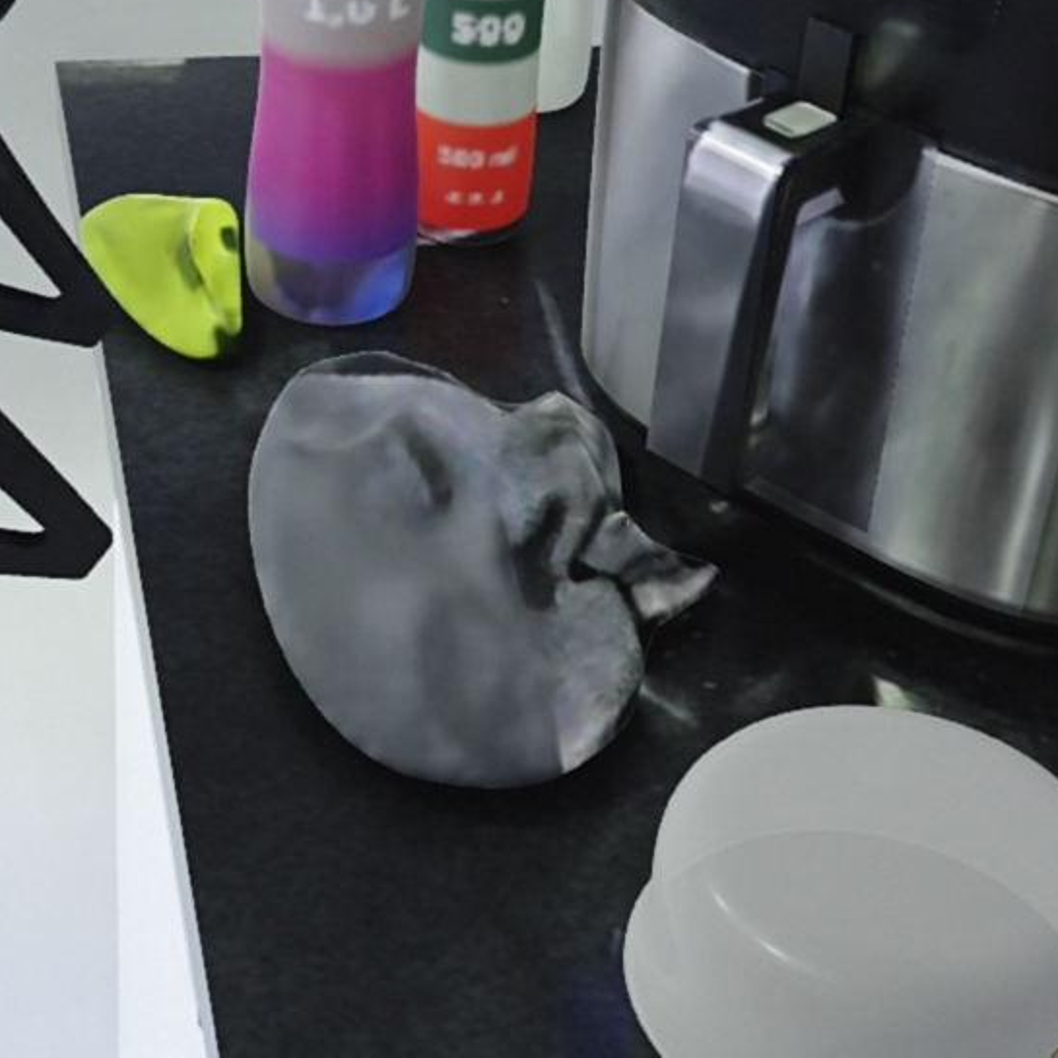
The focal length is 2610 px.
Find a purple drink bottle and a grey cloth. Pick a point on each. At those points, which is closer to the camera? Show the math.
Purple drink bottle: at (334, 70), depth ≈ 105.0 cm
Grey cloth: at (470, 598), depth ≈ 91.1 cm
Compare the depths: 91.1 < 105.0
Closer to the camera: grey cloth
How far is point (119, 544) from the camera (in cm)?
143.2
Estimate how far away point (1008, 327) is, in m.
0.88
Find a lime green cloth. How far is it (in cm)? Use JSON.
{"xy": [191, 313], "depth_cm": 109.0}
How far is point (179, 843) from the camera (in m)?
0.86
